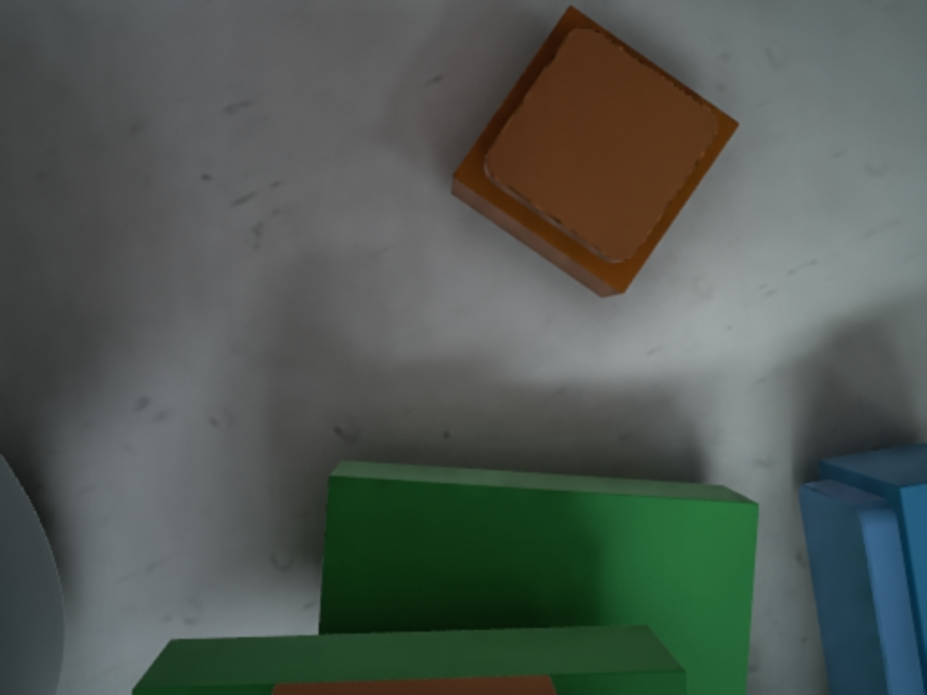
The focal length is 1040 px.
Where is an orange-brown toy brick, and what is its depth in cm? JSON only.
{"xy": [618, 125], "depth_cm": 15.2}
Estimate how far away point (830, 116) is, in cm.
17.7
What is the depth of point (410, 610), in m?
0.15
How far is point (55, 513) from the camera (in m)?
0.17
